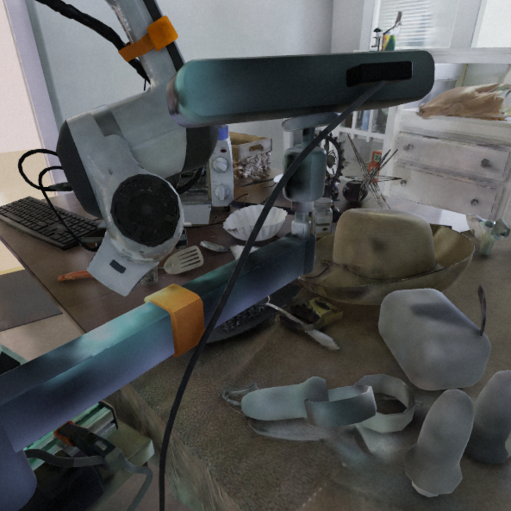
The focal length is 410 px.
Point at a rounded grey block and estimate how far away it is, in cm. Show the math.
Pixel: (444, 334)
Edge pixels: (386, 343), (484, 333)
Apparent size = √((484 − 386)² + (343 − 333)²) = 99 px
Real size ≈ 13.1 cm
Depth = focal length × real size / apparent size = 410 × 13.1 / 99 = 54.3 cm
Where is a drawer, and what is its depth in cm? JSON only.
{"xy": [483, 153], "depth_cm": 196.1}
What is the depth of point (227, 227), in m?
1.01
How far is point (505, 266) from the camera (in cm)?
85.7
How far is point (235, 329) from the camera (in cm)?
67.3
